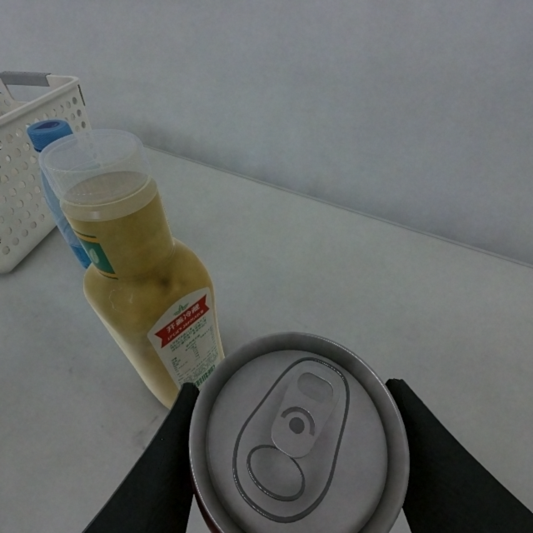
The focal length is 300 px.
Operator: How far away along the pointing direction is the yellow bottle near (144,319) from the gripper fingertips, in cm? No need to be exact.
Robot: 6 cm from the fingertips.
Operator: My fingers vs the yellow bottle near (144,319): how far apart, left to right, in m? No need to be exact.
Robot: Close to 0.07 m left.
